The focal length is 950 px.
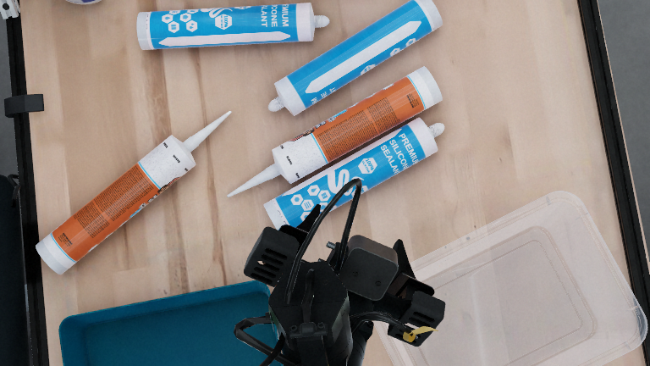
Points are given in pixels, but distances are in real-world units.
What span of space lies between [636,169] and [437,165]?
3.174 ft

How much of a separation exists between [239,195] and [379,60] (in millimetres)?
243

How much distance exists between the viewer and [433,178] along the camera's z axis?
3.887 feet

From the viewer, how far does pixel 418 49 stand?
1.213 meters

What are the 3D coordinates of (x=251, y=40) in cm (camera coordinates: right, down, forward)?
(-9.2, -17.9, 119.7)

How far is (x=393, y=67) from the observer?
121.1 centimetres

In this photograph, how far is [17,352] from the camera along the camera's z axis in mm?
1531

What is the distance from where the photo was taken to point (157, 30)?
119.2 cm

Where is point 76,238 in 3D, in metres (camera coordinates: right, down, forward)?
(-0.302, 0.067, 1.156)

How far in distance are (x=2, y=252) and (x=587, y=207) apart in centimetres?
93.2

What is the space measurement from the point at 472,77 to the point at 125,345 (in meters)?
0.547

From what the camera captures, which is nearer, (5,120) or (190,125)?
(190,125)

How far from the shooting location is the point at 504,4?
121.5 cm

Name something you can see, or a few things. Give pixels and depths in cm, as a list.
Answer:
- orange silicone sealant tube (400, 93): 115.6 cm

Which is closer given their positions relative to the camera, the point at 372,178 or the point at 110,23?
the point at 372,178

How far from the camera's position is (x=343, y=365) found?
739 millimetres

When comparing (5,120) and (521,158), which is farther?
(5,120)

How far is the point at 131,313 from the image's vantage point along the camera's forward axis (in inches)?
45.92
